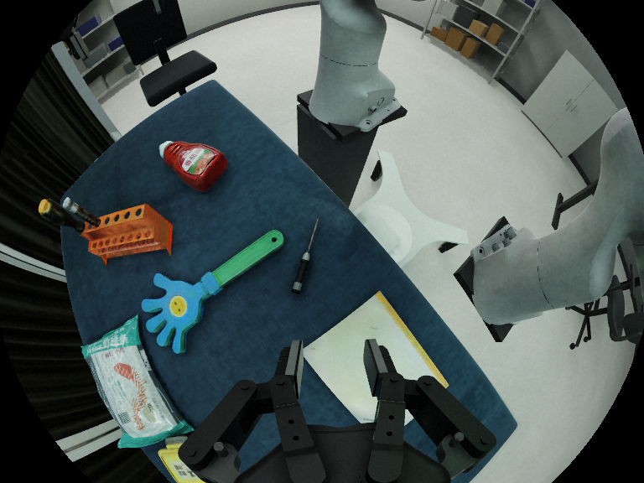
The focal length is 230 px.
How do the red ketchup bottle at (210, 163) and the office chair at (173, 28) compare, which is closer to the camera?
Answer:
red ketchup bottle
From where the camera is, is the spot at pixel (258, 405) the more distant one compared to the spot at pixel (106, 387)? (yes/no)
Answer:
no
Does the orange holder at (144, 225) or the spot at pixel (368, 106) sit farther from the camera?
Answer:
spot at pixel (368, 106)
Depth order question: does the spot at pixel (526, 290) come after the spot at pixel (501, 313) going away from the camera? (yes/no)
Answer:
no
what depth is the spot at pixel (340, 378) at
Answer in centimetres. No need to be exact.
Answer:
29
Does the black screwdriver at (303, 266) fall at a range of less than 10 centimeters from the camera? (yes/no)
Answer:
no
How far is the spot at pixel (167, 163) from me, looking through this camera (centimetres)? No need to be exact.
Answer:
35
